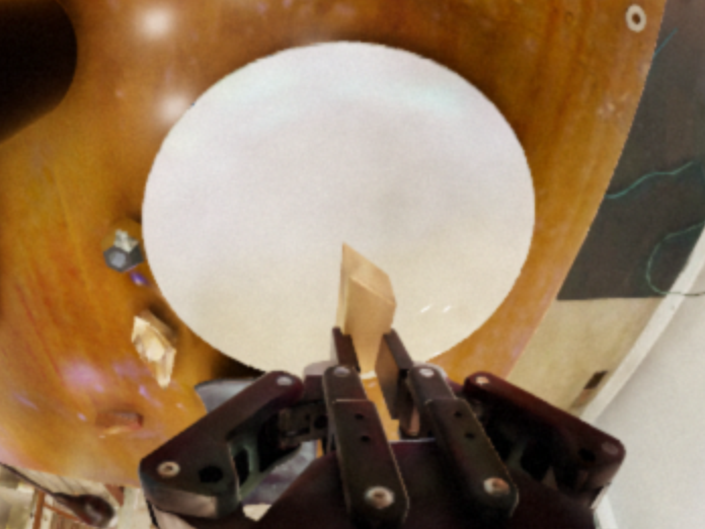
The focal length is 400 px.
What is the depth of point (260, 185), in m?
0.207
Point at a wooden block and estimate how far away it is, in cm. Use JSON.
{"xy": [361, 307], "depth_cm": 15.1}
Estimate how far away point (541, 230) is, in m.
0.231
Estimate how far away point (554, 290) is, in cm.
26.8
